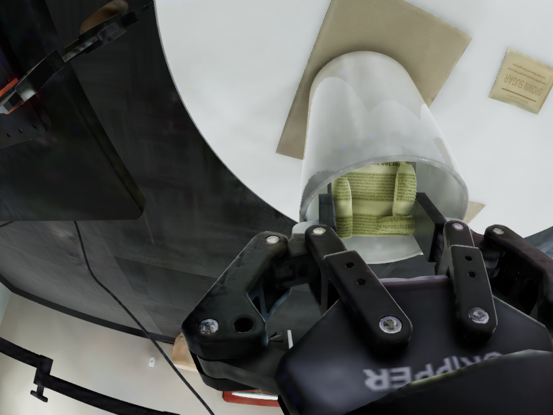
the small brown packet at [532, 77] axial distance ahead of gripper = 7.8 centimetres
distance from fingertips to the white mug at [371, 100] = 5.8 centimetres
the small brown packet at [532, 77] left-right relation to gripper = right
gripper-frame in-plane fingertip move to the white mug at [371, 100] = 0.2 centimetres left; 5.8 centimetres up
